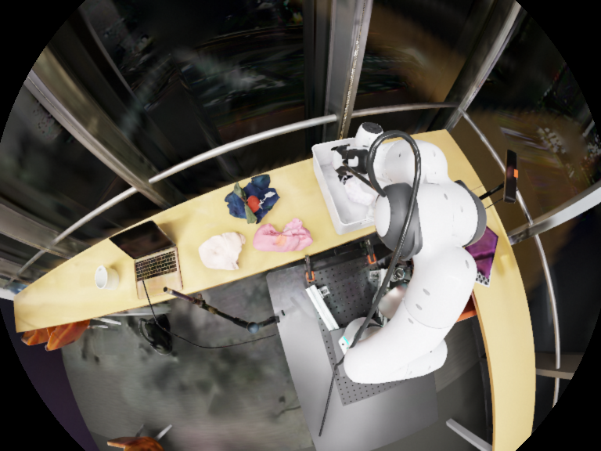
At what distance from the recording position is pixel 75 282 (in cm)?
85.0

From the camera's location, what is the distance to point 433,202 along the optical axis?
0.268m

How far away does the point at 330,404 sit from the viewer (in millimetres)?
675

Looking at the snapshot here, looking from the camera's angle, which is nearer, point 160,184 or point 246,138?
point 246,138

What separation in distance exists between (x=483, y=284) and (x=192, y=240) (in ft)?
4.905

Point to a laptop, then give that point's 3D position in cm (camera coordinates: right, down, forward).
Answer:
[155,268], at (-71.4, 21.4, 87.5)

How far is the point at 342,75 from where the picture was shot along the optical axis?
691 mm

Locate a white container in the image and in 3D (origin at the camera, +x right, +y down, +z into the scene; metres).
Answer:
[107, 276], at (-1.005, 0.263, 0.777)

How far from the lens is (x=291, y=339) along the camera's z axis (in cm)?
77.6

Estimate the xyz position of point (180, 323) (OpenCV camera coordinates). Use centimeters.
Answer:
(-101.0, 82.5, 147.9)

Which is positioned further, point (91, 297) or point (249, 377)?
point (249, 377)

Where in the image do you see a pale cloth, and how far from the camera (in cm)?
(228, 247), 82.3 cm

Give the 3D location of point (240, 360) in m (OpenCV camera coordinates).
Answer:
(-0.463, 1.044, 1.390)

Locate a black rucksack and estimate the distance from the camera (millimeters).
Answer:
(154, 333), 1300 millimeters

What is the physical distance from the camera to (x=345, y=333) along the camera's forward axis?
0.702 m

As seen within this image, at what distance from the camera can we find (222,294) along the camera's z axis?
1563 millimetres

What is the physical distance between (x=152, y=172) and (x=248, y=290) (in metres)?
1.084

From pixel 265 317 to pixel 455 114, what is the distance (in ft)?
6.664

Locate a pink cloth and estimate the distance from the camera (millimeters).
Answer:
(299,239), 843 millimeters

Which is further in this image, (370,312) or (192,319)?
(192,319)

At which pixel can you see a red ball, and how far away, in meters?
[254, 205], 0.881 meters

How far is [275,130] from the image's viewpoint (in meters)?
0.896

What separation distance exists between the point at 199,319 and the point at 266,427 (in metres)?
1.082
